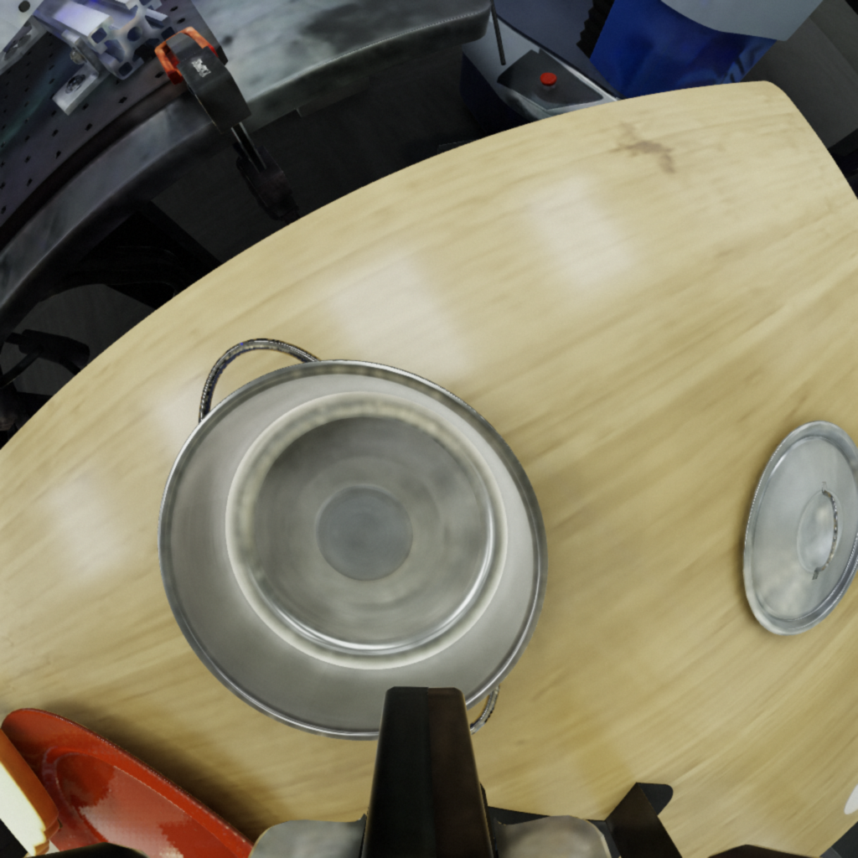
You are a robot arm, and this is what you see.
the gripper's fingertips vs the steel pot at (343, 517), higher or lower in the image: Lower.
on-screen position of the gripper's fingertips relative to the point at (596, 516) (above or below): Below.
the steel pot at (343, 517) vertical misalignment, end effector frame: Up by 2.0 cm.
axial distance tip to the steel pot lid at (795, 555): 10.2 cm.
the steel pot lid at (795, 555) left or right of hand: Right.
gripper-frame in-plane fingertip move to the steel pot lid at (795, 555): Right by 19.1 cm and down by 1.1 cm.
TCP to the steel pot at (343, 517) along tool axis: 11.0 cm.
